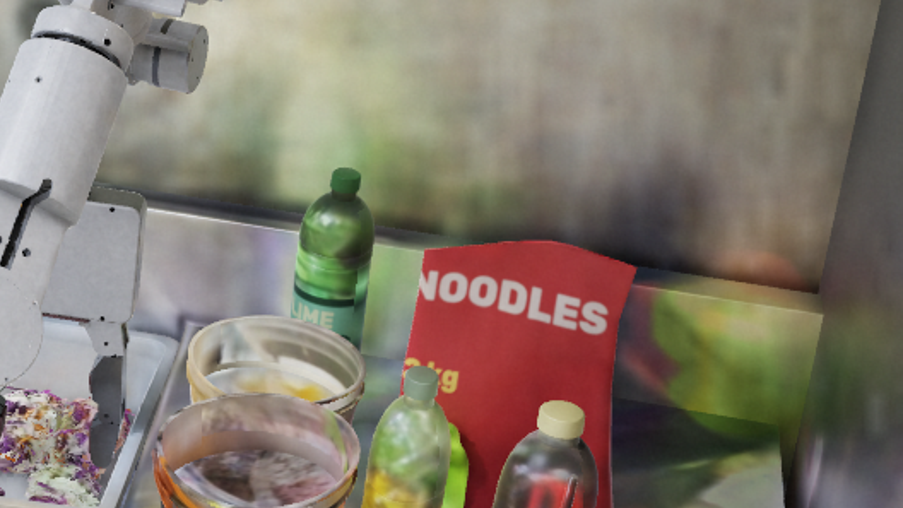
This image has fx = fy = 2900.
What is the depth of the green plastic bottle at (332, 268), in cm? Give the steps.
Physical size ≈ 7.5 cm
Edges: (295, 264), (369, 273)
Size in the image = √((369 − 295)² + (273 − 264)²) = 75 px
Depth = focal length × physical size / size in the image = 2900 × 7.5 / 75 = 290.0 cm
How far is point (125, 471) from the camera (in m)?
2.84
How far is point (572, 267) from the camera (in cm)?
261.6
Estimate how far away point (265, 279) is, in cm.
307.9
